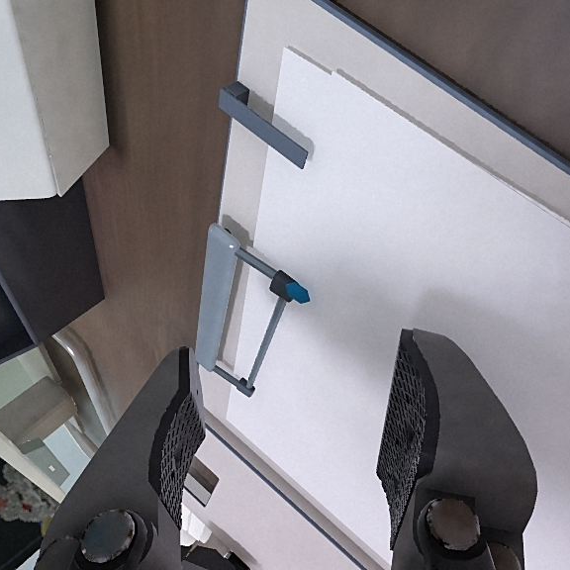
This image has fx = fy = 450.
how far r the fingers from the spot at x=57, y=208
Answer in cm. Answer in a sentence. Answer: It's 13.0 centimetres.
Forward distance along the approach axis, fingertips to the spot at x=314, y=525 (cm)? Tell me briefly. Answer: 1.0 centimetres ahead.
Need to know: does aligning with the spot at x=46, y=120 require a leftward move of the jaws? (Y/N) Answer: Y.
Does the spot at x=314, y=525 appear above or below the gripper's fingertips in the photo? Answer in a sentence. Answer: In the photo, the spot at x=314, y=525 is below the gripper's fingertips.
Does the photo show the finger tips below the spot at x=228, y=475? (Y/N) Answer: N.
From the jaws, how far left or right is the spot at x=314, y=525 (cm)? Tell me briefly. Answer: 0.2 centimetres right, roughly.
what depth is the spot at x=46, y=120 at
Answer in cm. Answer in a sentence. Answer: The depth is 11.9 centimetres.
